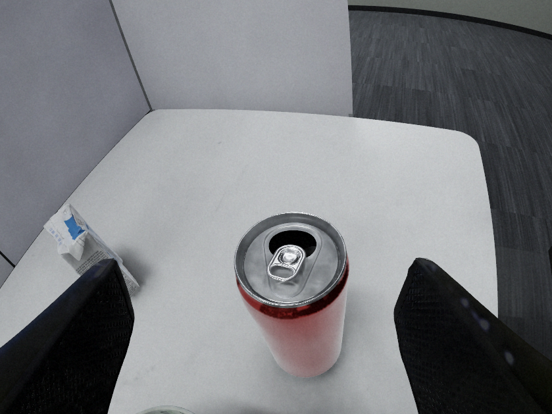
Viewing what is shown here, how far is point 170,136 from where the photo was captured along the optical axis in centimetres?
52.2

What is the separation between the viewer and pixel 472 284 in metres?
0.27

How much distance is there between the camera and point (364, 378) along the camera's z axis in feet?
0.77

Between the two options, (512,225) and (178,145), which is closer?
(178,145)

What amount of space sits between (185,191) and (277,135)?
15.9 centimetres

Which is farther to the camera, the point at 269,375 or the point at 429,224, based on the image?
the point at 429,224

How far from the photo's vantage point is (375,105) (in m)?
1.84

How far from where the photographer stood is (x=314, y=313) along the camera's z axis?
0.14 m

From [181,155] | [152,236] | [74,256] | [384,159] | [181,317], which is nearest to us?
[74,256]

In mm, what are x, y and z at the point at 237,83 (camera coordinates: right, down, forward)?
(-62, -204, 504)

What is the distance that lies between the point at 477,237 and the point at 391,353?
6.36 inches

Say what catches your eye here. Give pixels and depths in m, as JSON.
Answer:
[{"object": "red drink can", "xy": [290, 284], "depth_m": 0.147}]

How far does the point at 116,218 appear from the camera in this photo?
0.40 meters

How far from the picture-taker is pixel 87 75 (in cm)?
44.2

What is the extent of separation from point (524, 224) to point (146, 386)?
4.833 feet

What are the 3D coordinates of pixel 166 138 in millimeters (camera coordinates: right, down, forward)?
(-185, -116, 520)

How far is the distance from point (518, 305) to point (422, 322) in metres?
1.22

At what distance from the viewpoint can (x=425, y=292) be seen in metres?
0.07
